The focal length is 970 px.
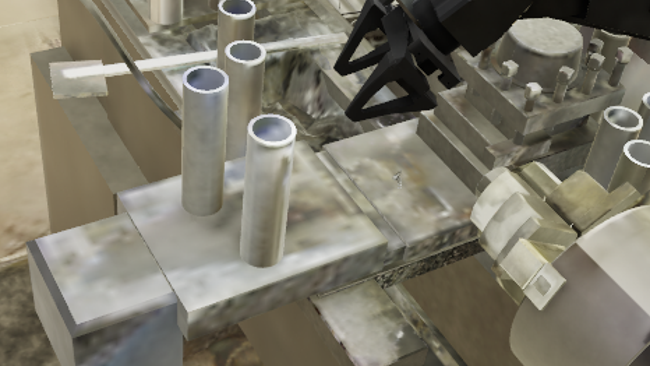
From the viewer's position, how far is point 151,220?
41.11 inches

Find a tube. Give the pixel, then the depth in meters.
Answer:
(274, 180), 0.927 meters

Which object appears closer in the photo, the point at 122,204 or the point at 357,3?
the point at 122,204

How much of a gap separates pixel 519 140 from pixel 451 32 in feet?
0.920

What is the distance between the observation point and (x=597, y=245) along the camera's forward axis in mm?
839

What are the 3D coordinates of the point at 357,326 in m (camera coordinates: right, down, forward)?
(0.035, 0.152, 1.029)

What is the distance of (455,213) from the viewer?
1127 mm

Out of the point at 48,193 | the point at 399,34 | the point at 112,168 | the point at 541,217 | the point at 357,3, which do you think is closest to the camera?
the point at 399,34

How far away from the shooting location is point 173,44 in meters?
1.441

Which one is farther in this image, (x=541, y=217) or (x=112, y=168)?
(x=112, y=168)

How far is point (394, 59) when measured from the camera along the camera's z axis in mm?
829

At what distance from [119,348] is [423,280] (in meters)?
0.525

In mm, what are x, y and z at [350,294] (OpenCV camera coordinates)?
(28, 121, 1062)

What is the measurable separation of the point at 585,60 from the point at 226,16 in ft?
1.397

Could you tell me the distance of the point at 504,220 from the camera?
92.1cm

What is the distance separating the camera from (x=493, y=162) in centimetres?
107.0

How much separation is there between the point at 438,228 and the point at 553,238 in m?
0.218

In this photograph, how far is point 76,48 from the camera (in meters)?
1.850
